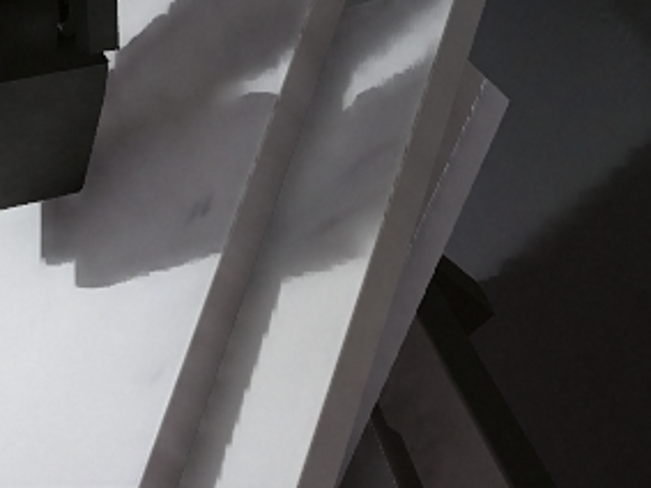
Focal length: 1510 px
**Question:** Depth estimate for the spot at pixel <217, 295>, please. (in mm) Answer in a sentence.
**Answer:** The spot at pixel <217, 295> has a depth from the camera of 316 mm.

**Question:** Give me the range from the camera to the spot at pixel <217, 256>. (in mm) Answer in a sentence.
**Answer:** The camera is separated from the spot at pixel <217, 256> by 320 mm.

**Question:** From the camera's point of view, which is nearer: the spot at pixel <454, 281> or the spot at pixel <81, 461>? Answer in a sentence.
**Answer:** Looking at the spot at pixel <454, 281> and the spot at pixel <81, 461>, what sits nearer the lens is the spot at pixel <81, 461>.

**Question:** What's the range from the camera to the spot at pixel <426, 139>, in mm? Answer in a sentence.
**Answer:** Along the camera's viewing axis, the spot at pixel <426, 139> is 315 mm out.

